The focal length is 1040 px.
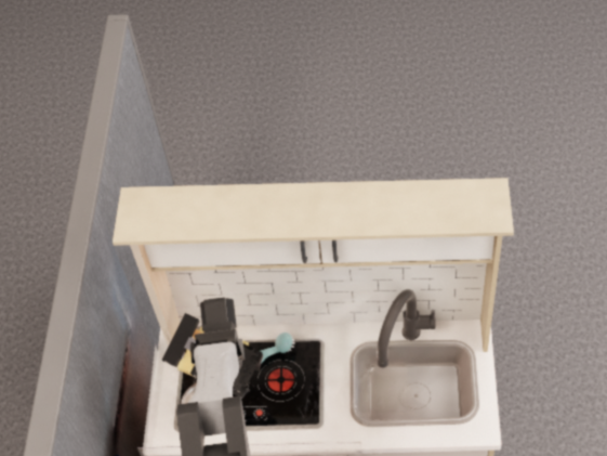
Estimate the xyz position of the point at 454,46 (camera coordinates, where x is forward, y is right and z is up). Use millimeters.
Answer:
(3437, 503, 600)

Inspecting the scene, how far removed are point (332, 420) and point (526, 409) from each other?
858mm

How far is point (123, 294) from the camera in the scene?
214.1 centimetres

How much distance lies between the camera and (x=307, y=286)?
1.967 m

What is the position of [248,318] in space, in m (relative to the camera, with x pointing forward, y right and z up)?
(2.064, -0.108, -0.181)

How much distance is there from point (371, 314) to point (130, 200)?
55.9 centimetres

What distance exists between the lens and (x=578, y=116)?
10.527 feet

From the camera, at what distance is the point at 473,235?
164.5 centimetres

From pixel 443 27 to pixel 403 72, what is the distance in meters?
0.248

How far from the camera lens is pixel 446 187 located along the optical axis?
1.701m

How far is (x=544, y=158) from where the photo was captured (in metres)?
3.116

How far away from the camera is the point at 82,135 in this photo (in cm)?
331.4

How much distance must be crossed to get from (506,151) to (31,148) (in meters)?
1.461

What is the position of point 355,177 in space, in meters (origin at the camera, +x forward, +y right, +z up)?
(3.129, 0.158, 0.152)

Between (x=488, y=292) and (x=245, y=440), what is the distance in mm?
619

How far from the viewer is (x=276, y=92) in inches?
132.54

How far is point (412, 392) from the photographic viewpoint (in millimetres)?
2029

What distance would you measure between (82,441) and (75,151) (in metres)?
1.607
